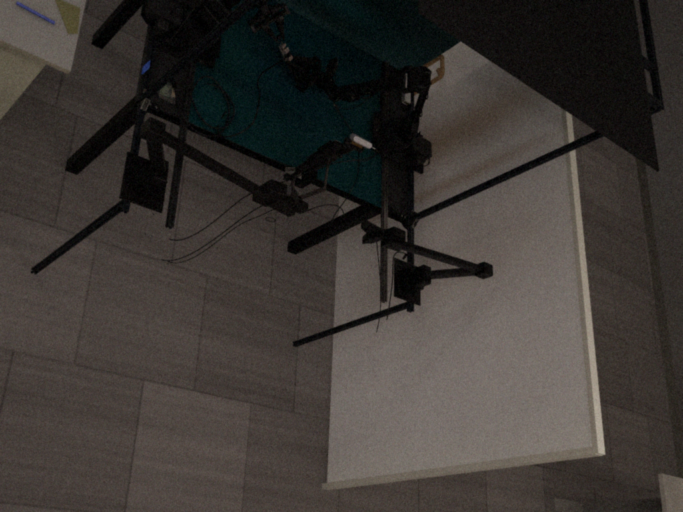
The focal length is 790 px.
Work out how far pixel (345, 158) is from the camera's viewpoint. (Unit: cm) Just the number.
305
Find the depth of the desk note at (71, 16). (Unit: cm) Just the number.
245
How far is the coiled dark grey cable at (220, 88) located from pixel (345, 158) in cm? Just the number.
58
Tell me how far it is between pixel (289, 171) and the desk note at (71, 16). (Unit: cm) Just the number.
87
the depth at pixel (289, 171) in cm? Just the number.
282
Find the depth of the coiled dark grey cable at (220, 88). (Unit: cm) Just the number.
272
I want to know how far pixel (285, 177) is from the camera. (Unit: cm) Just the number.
287
